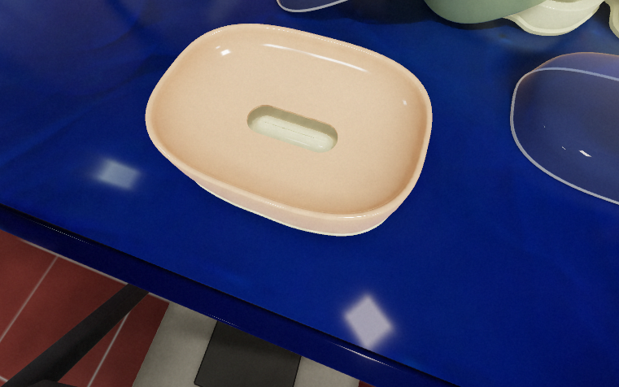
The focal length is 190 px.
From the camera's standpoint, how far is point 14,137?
0.409ft

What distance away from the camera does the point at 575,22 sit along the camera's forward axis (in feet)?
0.461

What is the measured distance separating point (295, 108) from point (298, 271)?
9.0 cm

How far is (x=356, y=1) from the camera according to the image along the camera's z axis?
15.9 centimetres

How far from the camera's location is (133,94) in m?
0.134

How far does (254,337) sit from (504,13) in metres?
0.578

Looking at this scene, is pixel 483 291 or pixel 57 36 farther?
pixel 57 36

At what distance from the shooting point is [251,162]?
0.095 m

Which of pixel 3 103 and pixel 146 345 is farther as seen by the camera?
pixel 146 345

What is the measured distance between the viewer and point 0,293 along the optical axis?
2.071 feet

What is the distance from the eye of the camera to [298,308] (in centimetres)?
9.3

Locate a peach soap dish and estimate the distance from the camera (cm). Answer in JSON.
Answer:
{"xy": [383, 100], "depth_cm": 10.1}

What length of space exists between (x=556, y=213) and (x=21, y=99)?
0.352 metres

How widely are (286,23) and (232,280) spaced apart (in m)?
0.192

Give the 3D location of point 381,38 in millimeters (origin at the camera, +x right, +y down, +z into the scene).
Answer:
(56, -120, 146)

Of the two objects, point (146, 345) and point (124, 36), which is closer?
point (124, 36)

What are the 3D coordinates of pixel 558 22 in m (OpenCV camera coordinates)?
(0.182, -0.125, 0.138)

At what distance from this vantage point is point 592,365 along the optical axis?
3.32 inches
